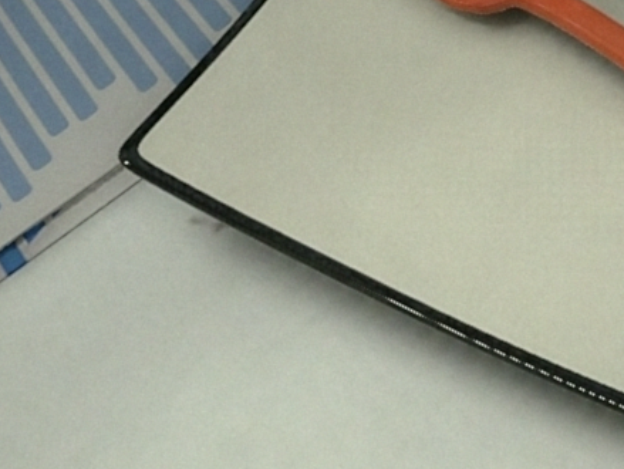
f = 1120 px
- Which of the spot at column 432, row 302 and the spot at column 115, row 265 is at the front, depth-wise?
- Measured from the camera, the closer of the spot at column 432, row 302 and the spot at column 115, row 265 is the spot at column 432, row 302.
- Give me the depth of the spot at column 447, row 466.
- From the look of it, the spot at column 447, row 466 is 22.4cm from the camera.
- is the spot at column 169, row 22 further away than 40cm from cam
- Nope.
